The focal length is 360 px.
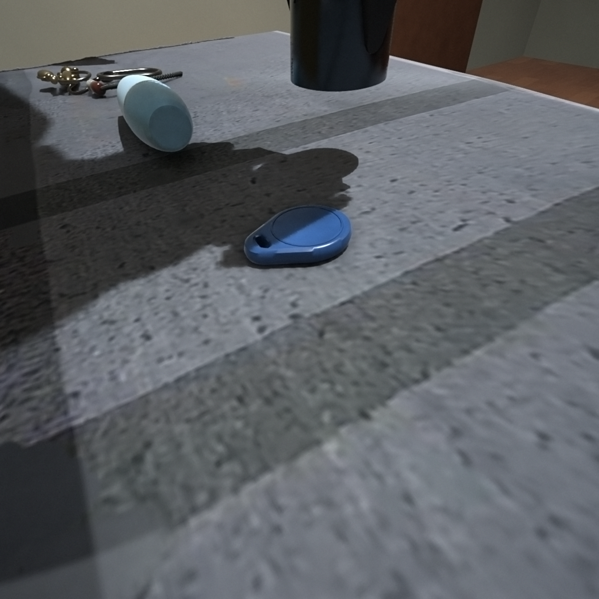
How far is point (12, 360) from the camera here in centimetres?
8.2

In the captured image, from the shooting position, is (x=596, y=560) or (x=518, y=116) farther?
(x=518, y=116)

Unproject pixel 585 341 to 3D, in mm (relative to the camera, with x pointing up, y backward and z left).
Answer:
(-9, -79, -63)

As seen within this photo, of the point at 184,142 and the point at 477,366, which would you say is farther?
the point at 184,142

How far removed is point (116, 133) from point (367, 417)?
0.195 metres

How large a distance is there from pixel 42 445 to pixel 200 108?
20.2 centimetres

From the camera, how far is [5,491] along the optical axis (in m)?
0.062

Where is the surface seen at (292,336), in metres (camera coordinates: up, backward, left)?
(-0.009, -0.084, 0.002)

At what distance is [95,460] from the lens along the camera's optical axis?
0.065 metres

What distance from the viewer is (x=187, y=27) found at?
116.7 centimetres

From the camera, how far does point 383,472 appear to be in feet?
0.200

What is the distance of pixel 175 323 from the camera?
8.8 cm

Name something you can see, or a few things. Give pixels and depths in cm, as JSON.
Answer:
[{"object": "blue key fob", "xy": [333, 232], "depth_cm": 10.3}, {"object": "metal keychain", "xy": [73, 75], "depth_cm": 25.2}, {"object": "cosmetic tube", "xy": [157, 128], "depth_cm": 14.1}]

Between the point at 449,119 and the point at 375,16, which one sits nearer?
the point at 375,16

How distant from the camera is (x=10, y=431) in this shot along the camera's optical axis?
0.229ft

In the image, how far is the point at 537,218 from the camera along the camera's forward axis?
113mm

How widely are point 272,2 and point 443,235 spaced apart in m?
1.545

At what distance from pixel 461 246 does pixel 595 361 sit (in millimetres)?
44
